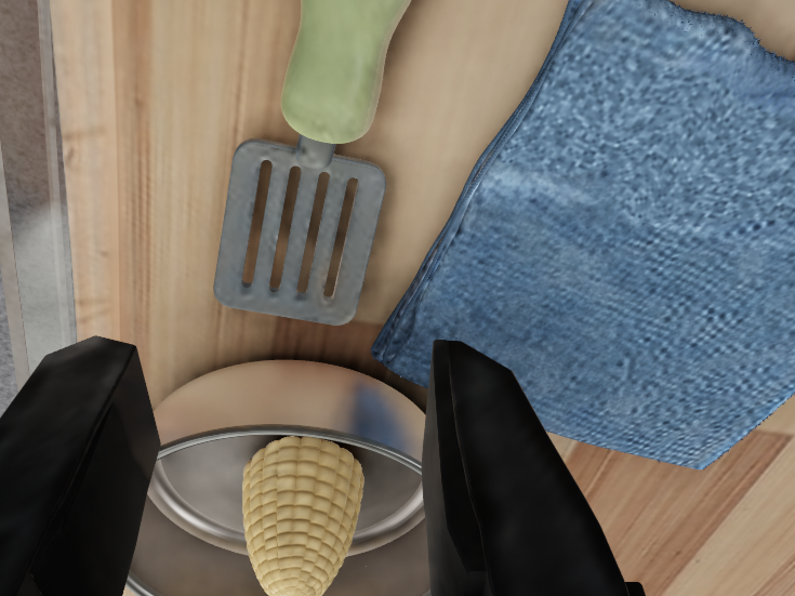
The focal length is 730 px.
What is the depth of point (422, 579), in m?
0.21
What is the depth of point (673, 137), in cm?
14.5
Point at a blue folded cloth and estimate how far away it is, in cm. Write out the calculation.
Pixel: (628, 303)
Endpoints: (575, 440), (787, 59)
Size in the image = √((787 − 575)² + (440 − 59)²) = 436 px
Actual size ≈ 10.3 cm
Distance from the camera = focal length × actual size ÷ size in the image = 730 × 10.3 ÷ 436 = 17.2 cm
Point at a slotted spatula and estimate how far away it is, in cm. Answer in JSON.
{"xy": [325, 64], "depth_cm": 12.3}
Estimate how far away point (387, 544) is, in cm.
23.1
